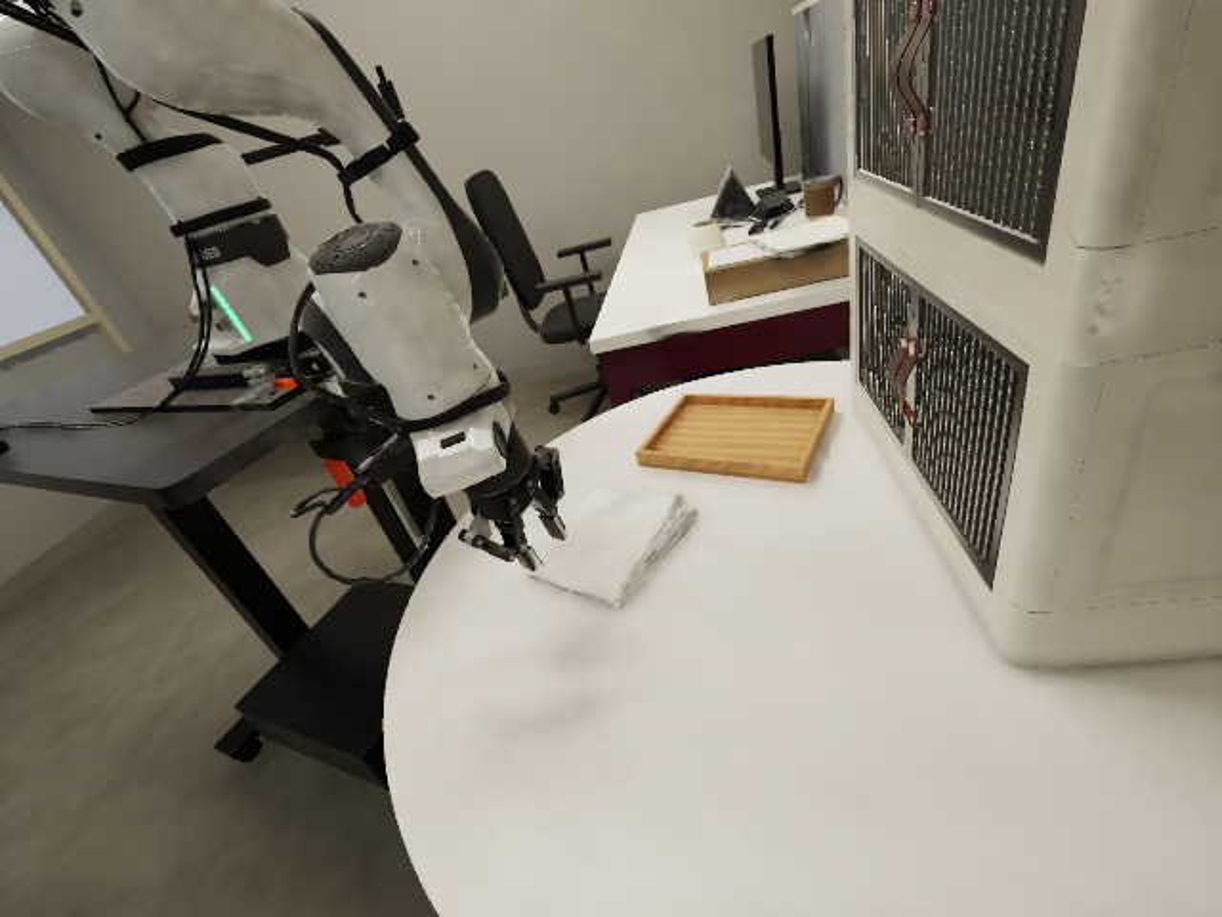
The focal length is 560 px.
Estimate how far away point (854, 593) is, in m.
0.545
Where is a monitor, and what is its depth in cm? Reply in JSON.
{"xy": [774, 144], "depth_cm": 191.3}
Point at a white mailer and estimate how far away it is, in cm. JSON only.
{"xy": [829, 224], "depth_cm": 129.0}
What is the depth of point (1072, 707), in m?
0.413
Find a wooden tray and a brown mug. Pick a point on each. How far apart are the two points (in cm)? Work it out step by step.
Wooden tray: at (715, 398), depth ≈ 90.3 cm
Brown mug: at (816, 195), depth ≈ 167.3 cm
Difference across the image ≈ 82.4 cm
Depth difference = 167.3 - 90.3 = 77.0 cm
Straight-line distance = √(difference across the image² + depth difference²) = √(82.4² + 77.0²) = 112.8 cm
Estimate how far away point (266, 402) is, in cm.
64.5
